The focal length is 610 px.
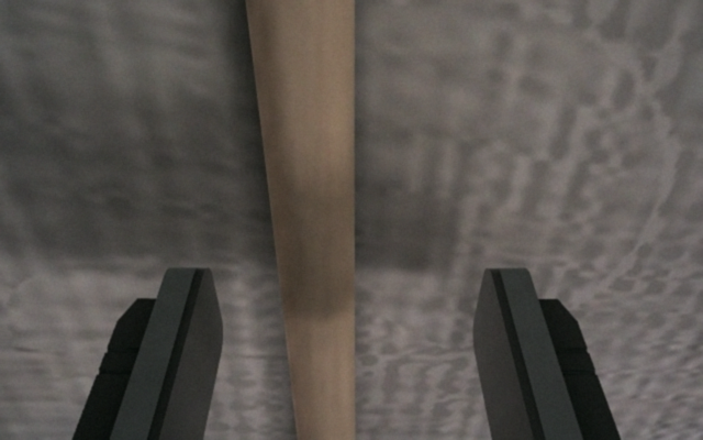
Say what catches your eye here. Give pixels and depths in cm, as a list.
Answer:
- wooden drumstick (308, 106): 8.5 cm

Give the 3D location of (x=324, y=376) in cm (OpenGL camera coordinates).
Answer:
(-0.6, -3.3, -12.8)

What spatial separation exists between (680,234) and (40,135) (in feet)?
0.408

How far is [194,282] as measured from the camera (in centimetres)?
10.2

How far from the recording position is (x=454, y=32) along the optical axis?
94mm

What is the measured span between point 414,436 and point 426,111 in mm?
109

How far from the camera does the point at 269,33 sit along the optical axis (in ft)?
0.259

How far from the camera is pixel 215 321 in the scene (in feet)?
0.372

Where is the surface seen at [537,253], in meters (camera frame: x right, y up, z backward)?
(0.039, -0.007, -0.128)

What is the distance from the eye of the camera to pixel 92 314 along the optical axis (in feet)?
0.445

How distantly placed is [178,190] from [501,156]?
6.0 centimetres

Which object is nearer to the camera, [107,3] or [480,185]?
[107,3]

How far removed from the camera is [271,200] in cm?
10.2

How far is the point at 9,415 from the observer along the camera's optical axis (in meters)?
0.162

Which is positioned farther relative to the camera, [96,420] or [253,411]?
[253,411]

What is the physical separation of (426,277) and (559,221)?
1.17 inches

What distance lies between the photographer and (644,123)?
10.7 centimetres

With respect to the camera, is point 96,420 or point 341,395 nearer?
point 96,420
